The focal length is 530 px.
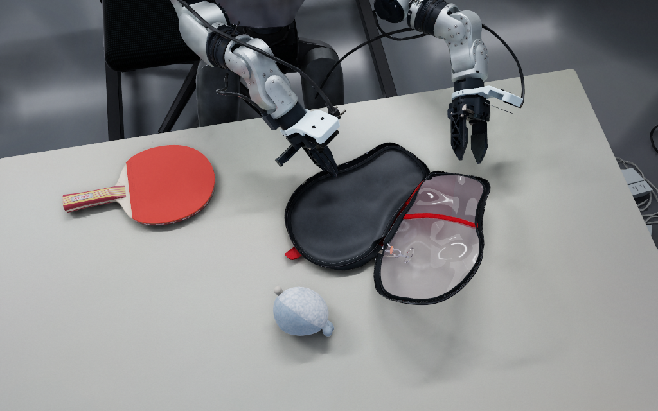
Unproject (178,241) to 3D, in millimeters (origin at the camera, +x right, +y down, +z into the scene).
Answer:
(-255, 61, 897)

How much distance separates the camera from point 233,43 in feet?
2.660

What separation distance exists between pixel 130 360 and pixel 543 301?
667 millimetres

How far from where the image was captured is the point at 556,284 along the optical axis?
885 mm

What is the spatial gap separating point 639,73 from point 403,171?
1.559 m

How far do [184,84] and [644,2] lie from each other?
1.866 metres

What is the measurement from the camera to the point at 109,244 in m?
0.892

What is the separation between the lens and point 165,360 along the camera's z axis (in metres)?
0.820

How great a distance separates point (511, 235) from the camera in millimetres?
918

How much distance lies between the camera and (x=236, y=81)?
1175mm

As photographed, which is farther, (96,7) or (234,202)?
(96,7)

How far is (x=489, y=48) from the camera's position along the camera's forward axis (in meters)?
2.051

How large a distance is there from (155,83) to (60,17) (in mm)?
504

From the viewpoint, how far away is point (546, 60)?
2037mm

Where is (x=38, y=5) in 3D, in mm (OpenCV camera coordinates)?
(-1137, -784, 2077)

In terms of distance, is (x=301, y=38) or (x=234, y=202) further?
(x=301, y=38)

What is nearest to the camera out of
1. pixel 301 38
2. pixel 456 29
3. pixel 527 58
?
pixel 456 29
